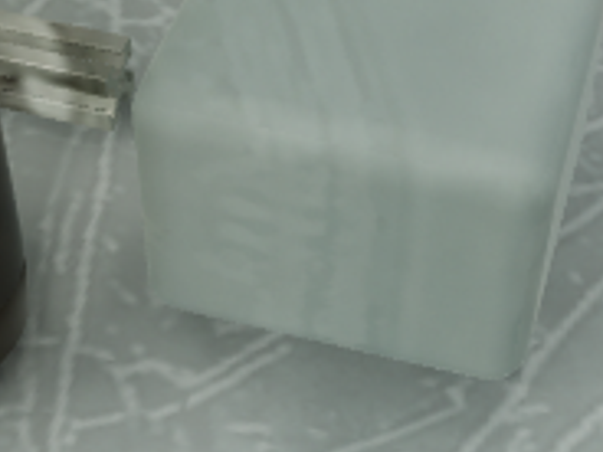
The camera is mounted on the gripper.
point (293, 391) camera depth (inches):
16.0
depth at point (77, 358) (inches):
16.2
camera-to-point (178, 384) distance (inches):
16.0
point (90, 437) depth value (inches):
15.6
